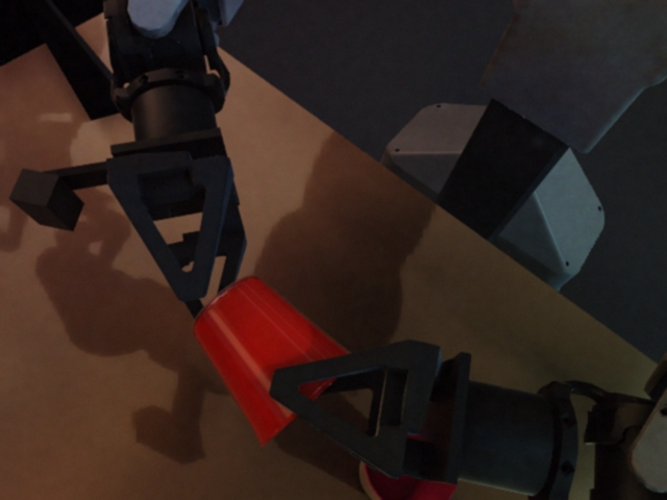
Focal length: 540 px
farther from viewpoint the spot at (357, 452) vs the spot at (82, 67)	spot at (82, 67)
camera depth of the red cup at (246, 345) (inches)	11.8
the spot at (53, 235) camera depth (inches)	21.8
the spot at (198, 365) to the red cup at (246, 345) dist (inches)	9.2
